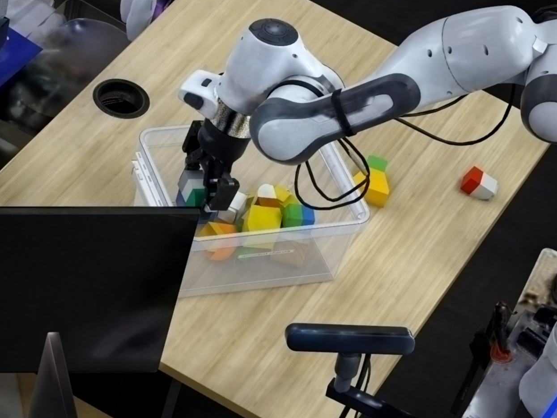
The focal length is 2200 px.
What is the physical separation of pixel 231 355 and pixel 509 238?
5.809 feet

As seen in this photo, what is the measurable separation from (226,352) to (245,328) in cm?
6.1

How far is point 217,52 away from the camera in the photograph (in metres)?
3.754

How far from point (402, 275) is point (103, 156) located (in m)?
0.512

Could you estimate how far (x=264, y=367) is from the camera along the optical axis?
3.269m

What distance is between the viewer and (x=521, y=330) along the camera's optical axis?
11.693ft

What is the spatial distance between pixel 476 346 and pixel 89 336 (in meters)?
0.756

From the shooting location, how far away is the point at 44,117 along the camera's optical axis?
4046mm

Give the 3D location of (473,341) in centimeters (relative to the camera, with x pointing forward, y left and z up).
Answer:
(358.4, -31.7, -21.5)

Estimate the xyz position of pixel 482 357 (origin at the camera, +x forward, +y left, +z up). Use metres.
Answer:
(3.595, -0.334, -0.243)

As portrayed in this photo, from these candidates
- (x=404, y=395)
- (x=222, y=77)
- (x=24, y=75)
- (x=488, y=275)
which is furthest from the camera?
(x=488, y=275)

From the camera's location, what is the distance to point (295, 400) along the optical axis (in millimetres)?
3237

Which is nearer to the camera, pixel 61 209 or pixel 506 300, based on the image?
pixel 61 209

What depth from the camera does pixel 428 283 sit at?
347.3cm

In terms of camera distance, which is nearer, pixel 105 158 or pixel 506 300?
pixel 105 158

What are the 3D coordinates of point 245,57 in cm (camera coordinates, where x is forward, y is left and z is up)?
(313.5, 4.7, 21.6)

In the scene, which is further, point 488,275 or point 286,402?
point 488,275

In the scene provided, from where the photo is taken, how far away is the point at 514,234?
16.230ft

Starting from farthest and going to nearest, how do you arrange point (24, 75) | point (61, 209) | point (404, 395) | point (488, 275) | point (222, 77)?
point (488, 275) > point (404, 395) > point (24, 75) > point (222, 77) > point (61, 209)

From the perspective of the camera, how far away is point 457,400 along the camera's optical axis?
3.687 metres

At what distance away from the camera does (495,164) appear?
371.4 centimetres

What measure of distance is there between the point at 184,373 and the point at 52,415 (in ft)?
1.680

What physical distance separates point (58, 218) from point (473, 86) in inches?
23.36
